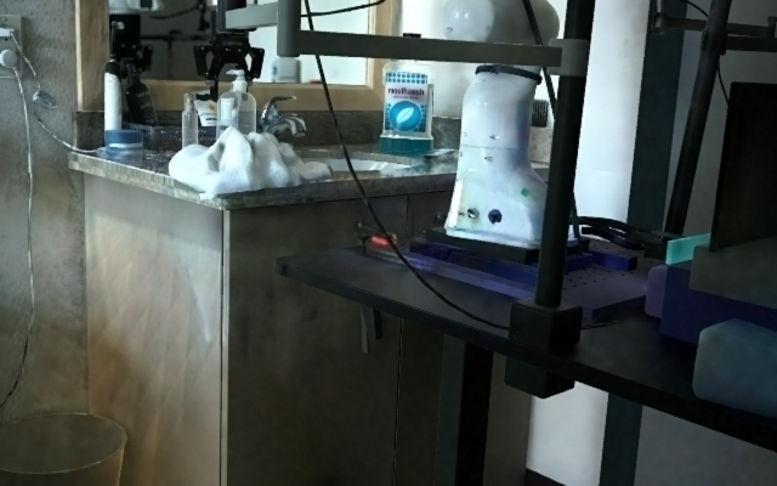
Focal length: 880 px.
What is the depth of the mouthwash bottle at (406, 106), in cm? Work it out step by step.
Actual span ≈ 11.1 cm
Opposite edges: (385, 106), (433, 107)
Span in the image = √((433 − 385)² + (107 − 106)²) = 48 px
Distance from the camera = focal length × actual span ÷ span in the image = 880 × 11.1 ÷ 48 = 203.5 cm
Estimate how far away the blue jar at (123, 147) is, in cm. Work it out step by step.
Actual span ≈ 5.6 cm
Opposite edges: (123, 130), (123, 160)
Span in the image = 160 − 130 = 30 px
Distance from the camera = focal length × actual span ÷ span in the image = 880 × 5.6 ÷ 30 = 164.3 cm
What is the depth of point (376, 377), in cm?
170.1
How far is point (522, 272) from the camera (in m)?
1.26
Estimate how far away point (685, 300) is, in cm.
106.7
